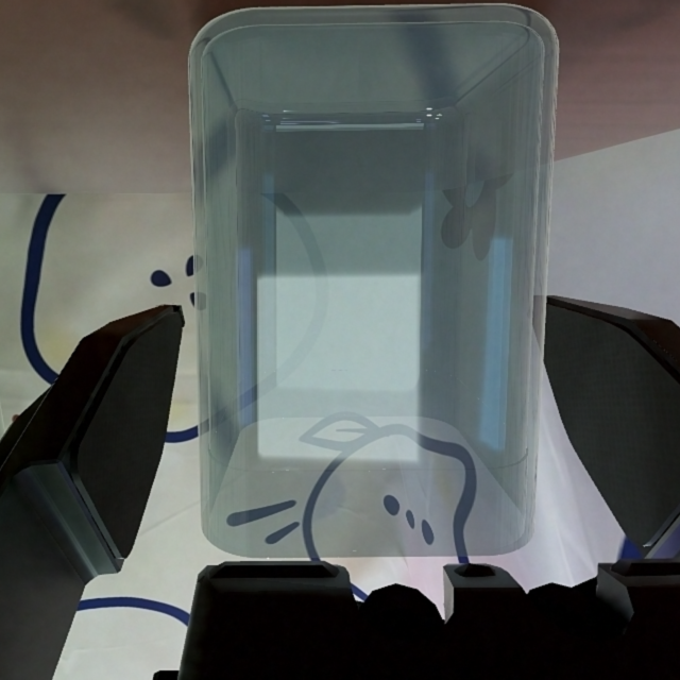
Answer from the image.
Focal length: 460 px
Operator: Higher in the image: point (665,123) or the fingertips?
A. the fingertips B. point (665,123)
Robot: B
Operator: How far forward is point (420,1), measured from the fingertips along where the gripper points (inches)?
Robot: 0.2 in
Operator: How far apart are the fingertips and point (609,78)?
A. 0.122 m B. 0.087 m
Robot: B
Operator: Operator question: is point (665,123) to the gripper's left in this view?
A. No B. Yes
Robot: A
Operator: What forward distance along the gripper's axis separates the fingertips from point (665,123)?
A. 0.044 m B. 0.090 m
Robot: B
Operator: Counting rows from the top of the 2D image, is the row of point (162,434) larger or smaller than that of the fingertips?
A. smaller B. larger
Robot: B
